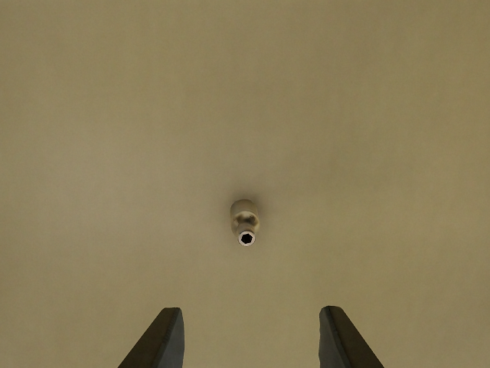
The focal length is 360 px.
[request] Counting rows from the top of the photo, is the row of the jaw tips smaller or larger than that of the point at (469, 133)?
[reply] Larger
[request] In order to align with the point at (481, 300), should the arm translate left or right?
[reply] Right
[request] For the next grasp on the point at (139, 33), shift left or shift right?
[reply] Left
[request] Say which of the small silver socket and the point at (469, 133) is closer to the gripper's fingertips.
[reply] The small silver socket
